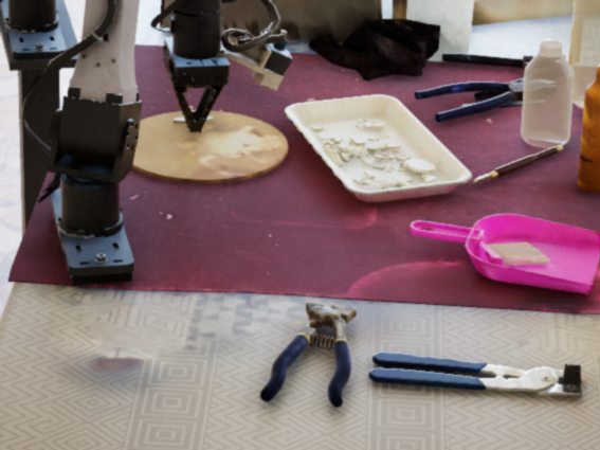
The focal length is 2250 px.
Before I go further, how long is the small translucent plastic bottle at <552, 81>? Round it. I'd guess 0.1 metres.
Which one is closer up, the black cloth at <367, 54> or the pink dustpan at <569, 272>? The pink dustpan is nearer.
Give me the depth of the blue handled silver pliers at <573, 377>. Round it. Estimated at 2.2 metres.
